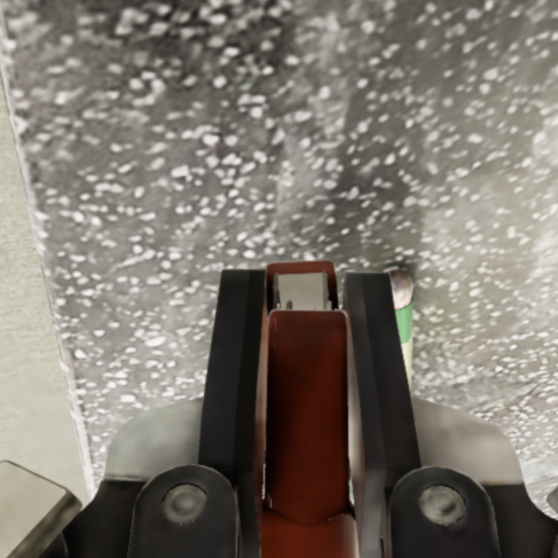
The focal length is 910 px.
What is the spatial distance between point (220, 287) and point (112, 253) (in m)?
0.051

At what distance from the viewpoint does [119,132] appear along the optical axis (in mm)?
156

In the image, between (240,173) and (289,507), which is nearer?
(289,507)

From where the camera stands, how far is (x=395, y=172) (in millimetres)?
177

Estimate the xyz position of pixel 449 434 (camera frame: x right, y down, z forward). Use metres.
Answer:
(0.022, 0.020, 0.118)

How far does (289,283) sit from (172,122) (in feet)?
0.129

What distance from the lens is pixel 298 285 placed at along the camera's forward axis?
138mm

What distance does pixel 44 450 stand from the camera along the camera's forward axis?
5.996ft

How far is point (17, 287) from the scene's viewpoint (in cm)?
145.2

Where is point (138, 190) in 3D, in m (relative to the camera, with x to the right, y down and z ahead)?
(-0.026, -0.016, 0.168)

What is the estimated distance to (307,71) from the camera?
0.506ft

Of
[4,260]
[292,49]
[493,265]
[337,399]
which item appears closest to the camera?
[337,399]

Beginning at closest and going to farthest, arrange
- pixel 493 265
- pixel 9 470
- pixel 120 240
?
pixel 9 470 → pixel 120 240 → pixel 493 265

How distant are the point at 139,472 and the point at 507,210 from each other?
0.361 feet

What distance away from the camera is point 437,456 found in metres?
0.116

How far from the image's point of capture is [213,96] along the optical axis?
6.08 inches

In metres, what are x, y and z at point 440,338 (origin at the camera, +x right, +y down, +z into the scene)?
(0.040, 0.015, 0.225)

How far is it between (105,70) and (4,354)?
1.504m

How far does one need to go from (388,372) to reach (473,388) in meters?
0.132

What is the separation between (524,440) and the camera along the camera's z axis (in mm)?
277

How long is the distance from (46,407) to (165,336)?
158.5 centimetres

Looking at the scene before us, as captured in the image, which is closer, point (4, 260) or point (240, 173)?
point (240, 173)

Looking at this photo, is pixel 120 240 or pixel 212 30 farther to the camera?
pixel 120 240
